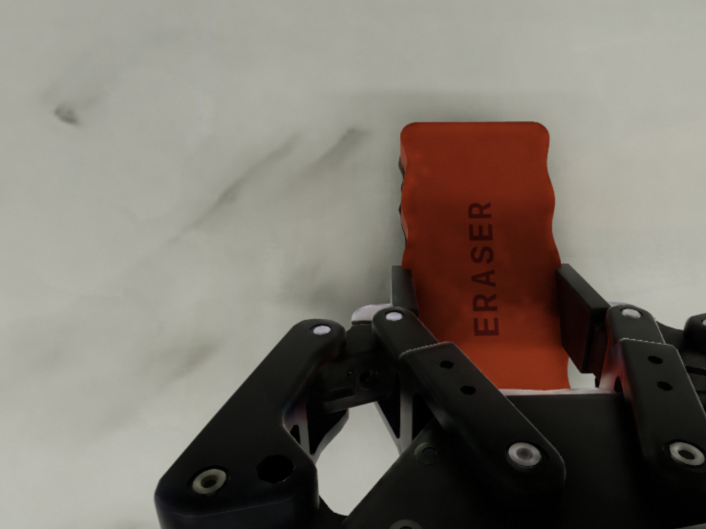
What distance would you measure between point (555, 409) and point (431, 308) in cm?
6.8

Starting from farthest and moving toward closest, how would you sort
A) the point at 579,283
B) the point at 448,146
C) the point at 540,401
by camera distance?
the point at 448,146
the point at 579,283
the point at 540,401

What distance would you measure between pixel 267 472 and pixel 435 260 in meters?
0.096

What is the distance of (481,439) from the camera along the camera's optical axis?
0.249ft

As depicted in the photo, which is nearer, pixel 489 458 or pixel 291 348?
pixel 489 458

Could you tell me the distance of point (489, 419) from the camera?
0.263 ft

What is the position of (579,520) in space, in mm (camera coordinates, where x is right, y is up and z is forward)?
(34, -38, 69)

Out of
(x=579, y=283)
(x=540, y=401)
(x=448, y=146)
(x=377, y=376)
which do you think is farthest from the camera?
(x=448, y=146)

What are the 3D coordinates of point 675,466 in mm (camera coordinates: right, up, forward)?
(49, -31, 68)

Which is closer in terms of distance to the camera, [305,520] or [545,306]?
[305,520]

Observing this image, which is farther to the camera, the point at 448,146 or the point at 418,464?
the point at 448,146

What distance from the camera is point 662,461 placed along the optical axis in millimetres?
69

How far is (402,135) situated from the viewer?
0.566ft

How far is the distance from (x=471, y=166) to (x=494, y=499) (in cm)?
12.0

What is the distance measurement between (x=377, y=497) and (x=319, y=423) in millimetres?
48

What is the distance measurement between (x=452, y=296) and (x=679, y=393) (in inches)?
3.15

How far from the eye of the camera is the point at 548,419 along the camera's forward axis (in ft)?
0.292

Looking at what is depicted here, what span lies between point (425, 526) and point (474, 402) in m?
0.023

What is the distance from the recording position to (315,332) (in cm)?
11.8

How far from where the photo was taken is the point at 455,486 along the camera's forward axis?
3.01 inches

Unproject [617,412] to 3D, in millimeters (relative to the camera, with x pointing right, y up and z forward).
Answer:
(52, -29, 90)

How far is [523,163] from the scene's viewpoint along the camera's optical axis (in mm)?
166

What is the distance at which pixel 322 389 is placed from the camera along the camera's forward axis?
0.120 m
